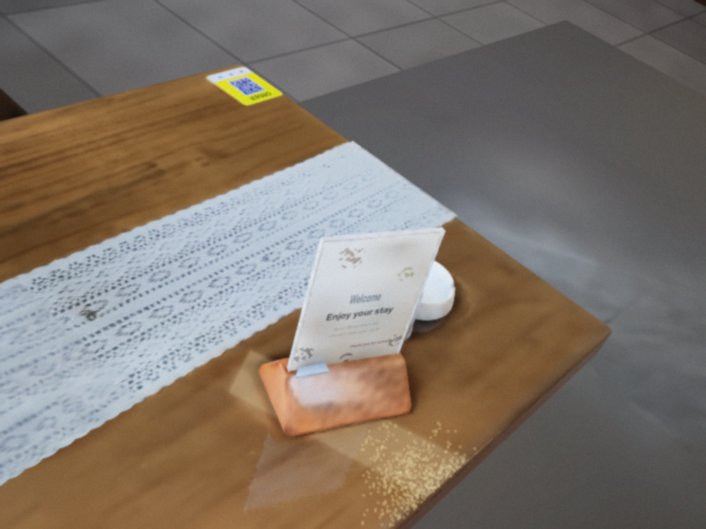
Operator: Need to know if the menu card at (x=341, y=365) is further from the camera than the spot at (x=199, y=108).
Robot: No.
Operator: Need to know if the spot at (x=404, y=233) is further from the camera than the spot at (x=310, y=129).
Robot: No.
Operator: Find the distance between the spot at (x=157, y=513) and the camera. Round it. Tell me briefly.
Robot: Estimated at 0.64 metres.
Operator: Depth of the spot at (x=173, y=436) from the viewer? Round it. Tell me briefly.
Robot: Estimated at 0.69 metres.
Operator: Camera distance of the spot at (x=457, y=467)? Round it. Answer in a sentence.
Robot: The camera is 0.74 metres from the spot at (x=457, y=467).
